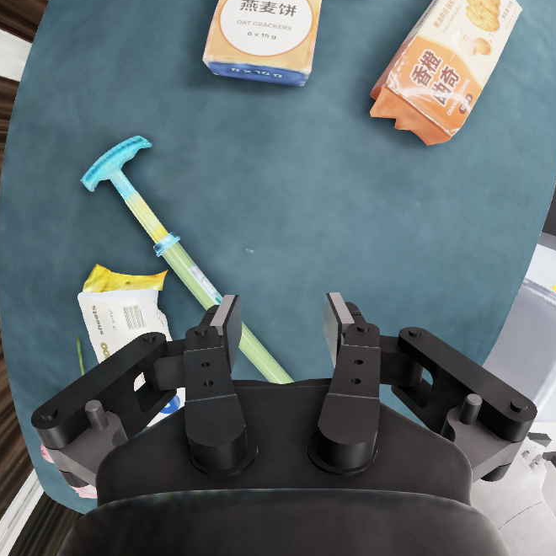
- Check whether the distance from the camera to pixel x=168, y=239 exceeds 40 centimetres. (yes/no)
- no
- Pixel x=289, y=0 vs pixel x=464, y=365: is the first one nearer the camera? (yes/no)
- no
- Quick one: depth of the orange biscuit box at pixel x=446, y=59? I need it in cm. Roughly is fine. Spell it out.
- twenty-three centimetres
